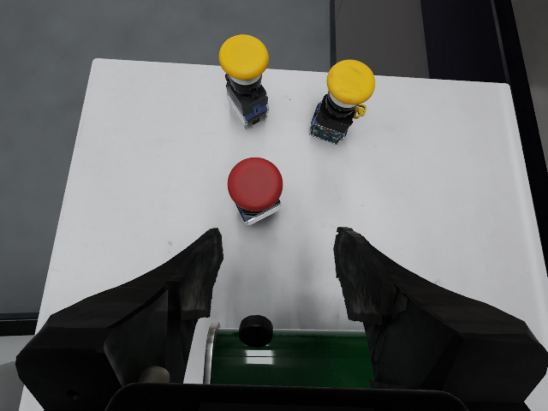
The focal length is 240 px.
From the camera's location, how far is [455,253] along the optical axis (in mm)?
232

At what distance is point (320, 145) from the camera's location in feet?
0.810

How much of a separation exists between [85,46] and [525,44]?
59.48 inches

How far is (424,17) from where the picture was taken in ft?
1.468

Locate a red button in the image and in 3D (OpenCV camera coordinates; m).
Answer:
(252, 187), at (-0.014, -0.012, 0.155)

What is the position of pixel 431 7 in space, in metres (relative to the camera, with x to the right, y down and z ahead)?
(0.282, -0.356, 0.430)

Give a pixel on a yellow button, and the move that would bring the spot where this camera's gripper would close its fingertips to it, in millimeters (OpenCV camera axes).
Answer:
[241,57], offset (-27, -126, 61)

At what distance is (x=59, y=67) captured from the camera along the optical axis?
106.3 centimetres

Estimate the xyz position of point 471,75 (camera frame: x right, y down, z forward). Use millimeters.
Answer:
(281, -184, 340)

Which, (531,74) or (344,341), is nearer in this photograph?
(344,341)

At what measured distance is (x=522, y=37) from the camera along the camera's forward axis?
0.274m

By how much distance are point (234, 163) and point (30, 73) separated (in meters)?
1.419

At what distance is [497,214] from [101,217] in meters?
0.387

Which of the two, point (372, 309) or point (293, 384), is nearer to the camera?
point (372, 309)

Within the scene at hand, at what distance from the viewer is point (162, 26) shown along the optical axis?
113.6cm

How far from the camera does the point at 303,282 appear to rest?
21.9cm

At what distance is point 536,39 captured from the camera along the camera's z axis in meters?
0.260

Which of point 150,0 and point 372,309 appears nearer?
point 372,309

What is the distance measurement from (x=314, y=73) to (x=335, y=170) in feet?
0.375
